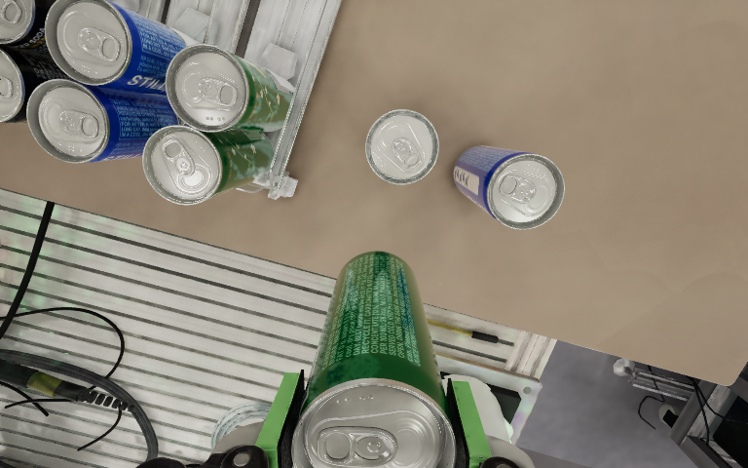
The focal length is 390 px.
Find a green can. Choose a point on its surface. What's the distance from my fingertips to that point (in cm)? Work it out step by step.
Where the fingertips would meet: at (375, 392), depth ≈ 15.2 cm
Green can: at (242, 95), depth ≈ 24.4 cm
Forward = object depth - fingertip depth = 24.4 - 15.2 = 9.2 cm
Right of the fingertips ≈ -8.4 cm
Down from the fingertips ≈ -14.9 cm
Total distance = √(forward² + right² + down²) = √(9.2² + (-8.4)² + (-14.9)²) = 19.4 cm
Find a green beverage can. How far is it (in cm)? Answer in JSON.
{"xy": [397, 399], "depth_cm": 12.0}
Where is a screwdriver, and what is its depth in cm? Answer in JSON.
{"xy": [432, 322], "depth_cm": 57.5}
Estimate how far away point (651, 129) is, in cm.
37.6
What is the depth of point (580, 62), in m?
0.362
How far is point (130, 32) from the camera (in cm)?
23.3
